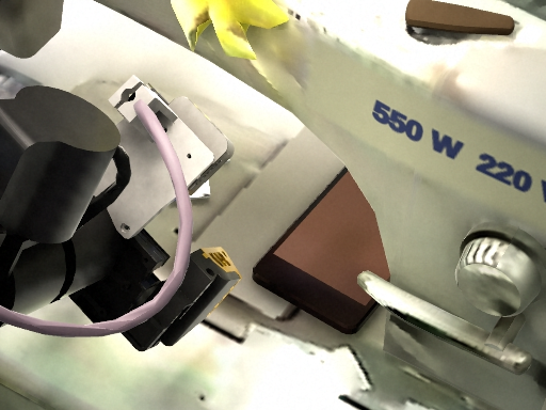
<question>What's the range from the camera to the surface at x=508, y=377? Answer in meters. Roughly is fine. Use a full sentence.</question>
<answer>The depth of the surface at x=508, y=377 is 1.03m.</answer>
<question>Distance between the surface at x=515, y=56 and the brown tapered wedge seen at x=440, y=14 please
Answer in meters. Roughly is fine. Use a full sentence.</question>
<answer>The 3D distance between the surface at x=515, y=56 and the brown tapered wedge seen at x=440, y=14 comes to 0.05m.</answer>
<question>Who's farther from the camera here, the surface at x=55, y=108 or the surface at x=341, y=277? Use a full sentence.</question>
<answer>Between the surface at x=341, y=277 and the surface at x=55, y=108, the one that lies farther from the camera is the surface at x=341, y=277.</answer>
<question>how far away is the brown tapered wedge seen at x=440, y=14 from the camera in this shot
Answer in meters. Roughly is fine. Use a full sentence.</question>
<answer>The z-distance from the camera to the brown tapered wedge seen at x=440, y=14 is 0.93m.</answer>
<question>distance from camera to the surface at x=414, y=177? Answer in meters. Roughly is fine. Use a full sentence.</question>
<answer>The distance between the lens and the surface at x=414, y=177 is 0.96m.</answer>
